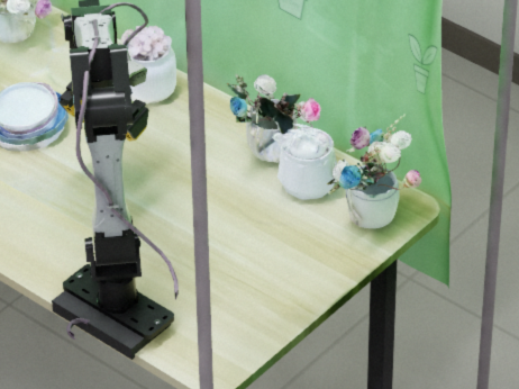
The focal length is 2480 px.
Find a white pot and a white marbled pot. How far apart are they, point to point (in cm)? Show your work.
White pot: at (301, 177), depth ≈ 433.4 cm
White marbled pot: at (365, 213), depth ≈ 428.7 cm
Difference across the image ≈ 12.8 cm
Depth difference = 433.4 − 428.7 = 4.7 cm
Distance = √(difference across the image² + depth difference²) = √(12.8² + 4.7²) = 13.6 cm
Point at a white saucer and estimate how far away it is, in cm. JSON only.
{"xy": [35, 111], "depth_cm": 447.5}
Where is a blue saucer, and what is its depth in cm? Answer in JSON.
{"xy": [62, 117], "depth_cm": 449.3}
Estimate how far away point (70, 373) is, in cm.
509.0
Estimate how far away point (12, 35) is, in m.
4.672
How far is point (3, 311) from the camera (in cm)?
521.9
